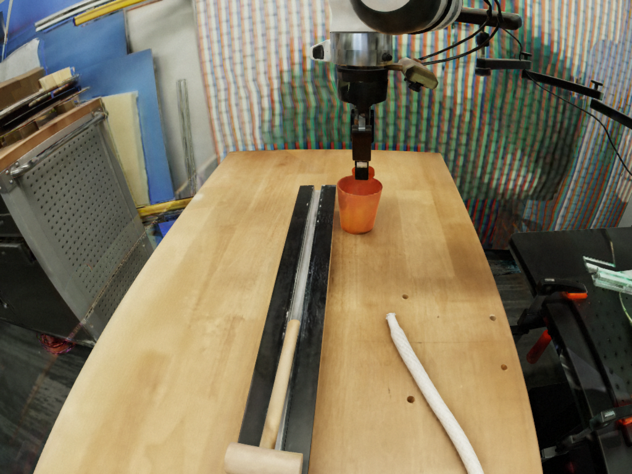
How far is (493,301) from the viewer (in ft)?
1.42

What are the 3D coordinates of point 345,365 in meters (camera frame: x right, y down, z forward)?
(0.036, 0.156, 0.377)

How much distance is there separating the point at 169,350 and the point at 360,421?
266 mm

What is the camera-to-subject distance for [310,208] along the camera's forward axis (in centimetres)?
54.6

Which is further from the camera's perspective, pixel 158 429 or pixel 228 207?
pixel 228 207

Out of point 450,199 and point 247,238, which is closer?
point 247,238

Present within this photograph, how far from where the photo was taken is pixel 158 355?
0.39 meters

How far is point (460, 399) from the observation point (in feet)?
1.06

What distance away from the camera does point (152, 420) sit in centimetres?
31.6

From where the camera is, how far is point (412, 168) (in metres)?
0.77

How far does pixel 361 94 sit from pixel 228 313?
35.9 cm

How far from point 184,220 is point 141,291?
0.657 ft

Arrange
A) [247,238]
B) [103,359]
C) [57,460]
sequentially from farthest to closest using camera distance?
[247,238] → [103,359] → [57,460]

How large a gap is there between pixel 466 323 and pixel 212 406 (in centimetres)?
34.6

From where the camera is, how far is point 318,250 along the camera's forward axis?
0.46 metres

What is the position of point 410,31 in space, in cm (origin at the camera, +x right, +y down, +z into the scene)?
(9.4, -20.4, 27.4)

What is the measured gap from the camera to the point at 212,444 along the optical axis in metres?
0.30
